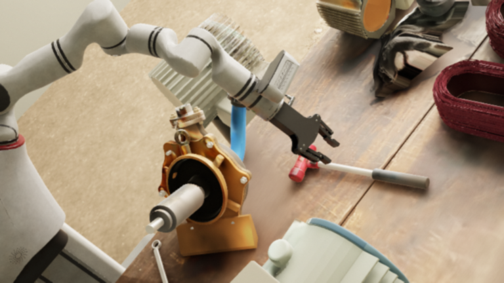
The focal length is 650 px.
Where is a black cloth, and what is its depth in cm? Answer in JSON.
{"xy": [410, 33], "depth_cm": 137.0}
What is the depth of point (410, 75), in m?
1.364
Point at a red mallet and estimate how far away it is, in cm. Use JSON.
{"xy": [298, 175], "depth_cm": 134.0}
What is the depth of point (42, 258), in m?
1.458
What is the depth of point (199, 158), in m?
1.277
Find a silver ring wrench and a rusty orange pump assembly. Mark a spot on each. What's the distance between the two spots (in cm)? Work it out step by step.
Silver ring wrench: at (159, 263), depth ≈ 137.4 cm
Rusty orange pump assembly: at (207, 183), depth ≈ 131.1 cm
Difference in the image plane ≈ 20.3 cm
Depth difference = 137.4 − 131.1 = 6.3 cm
Distance = √(difference in the image plane² + depth difference²) = √(20.3² + 6.3²) = 21.3 cm
